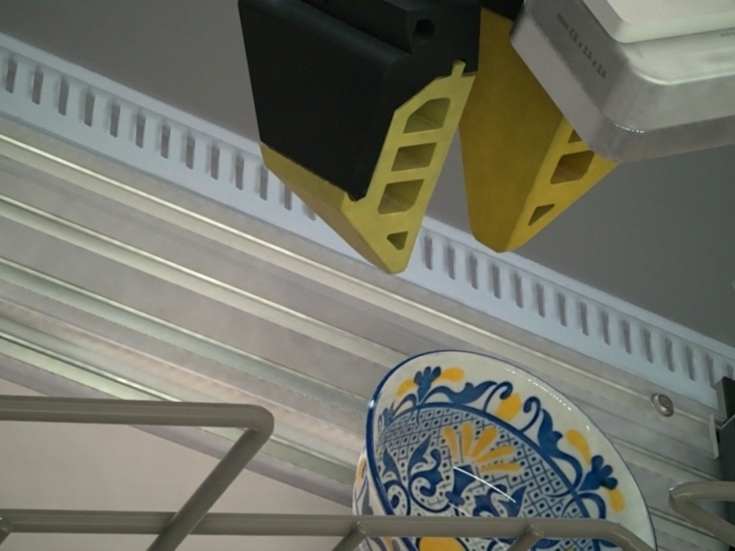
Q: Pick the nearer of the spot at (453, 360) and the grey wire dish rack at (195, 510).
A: grey wire dish rack at (195, 510)
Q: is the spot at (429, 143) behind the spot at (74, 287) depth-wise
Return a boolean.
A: False
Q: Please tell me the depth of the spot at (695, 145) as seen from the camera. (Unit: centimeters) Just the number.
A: 52.1
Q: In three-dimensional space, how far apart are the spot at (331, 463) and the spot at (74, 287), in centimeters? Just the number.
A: 11.6
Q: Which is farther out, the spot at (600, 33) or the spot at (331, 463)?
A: spot at (331, 463)
